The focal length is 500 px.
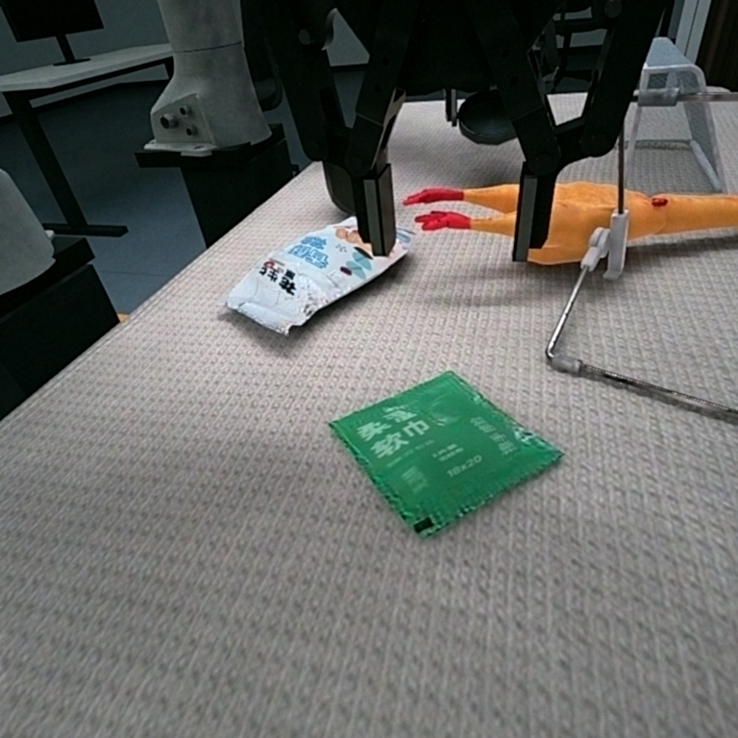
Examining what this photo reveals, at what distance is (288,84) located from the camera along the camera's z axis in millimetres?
195

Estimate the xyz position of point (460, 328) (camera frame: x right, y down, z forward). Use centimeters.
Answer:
(7.0, -3.1, 37.7)

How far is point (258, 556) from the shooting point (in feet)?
0.794

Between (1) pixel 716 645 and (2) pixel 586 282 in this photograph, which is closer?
(1) pixel 716 645

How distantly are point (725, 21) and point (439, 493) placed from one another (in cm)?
136.7

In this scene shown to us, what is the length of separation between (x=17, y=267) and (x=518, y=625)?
525 millimetres

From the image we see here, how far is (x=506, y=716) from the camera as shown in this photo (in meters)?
0.180

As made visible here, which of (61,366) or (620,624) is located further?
(61,366)

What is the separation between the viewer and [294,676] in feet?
0.651

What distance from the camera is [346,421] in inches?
12.03

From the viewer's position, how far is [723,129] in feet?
2.248

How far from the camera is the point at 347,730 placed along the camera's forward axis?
7.17 inches

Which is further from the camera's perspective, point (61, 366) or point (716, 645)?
point (61, 366)

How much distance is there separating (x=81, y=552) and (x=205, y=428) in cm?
9.5

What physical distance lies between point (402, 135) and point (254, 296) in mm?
565

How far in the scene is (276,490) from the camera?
27.3 centimetres

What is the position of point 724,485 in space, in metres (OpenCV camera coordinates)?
(0.175, 0.058, 0.245)
